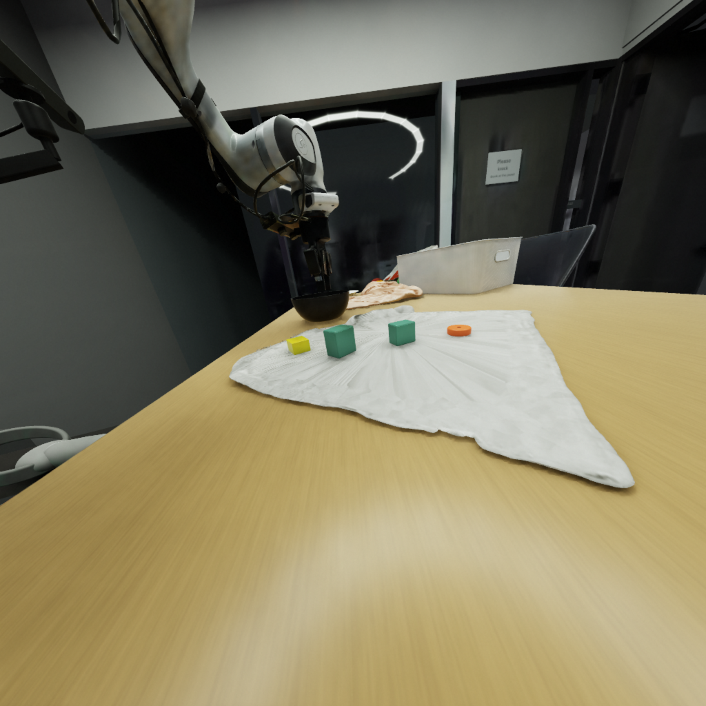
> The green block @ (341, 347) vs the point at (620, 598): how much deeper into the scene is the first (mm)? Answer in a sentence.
Relative to the camera, the green block @ (341, 347) is deeper than the point at (620, 598) by 235 millimeters.
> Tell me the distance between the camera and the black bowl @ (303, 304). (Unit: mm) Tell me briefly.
The black bowl @ (303, 304) is at a depth of 555 millimeters.
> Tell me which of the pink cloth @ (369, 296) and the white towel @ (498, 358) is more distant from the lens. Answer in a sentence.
Between the pink cloth @ (369, 296) and the white towel @ (498, 358), the one lying at greater depth is the pink cloth.
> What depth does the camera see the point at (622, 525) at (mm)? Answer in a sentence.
The range from the camera to the point at (622, 525) is 94 millimeters.
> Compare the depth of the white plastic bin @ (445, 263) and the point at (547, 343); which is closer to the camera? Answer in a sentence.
Of the white plastic bin @ (445, 263) and the point at (547, 343), the camera is closer to the point at (547, 343).
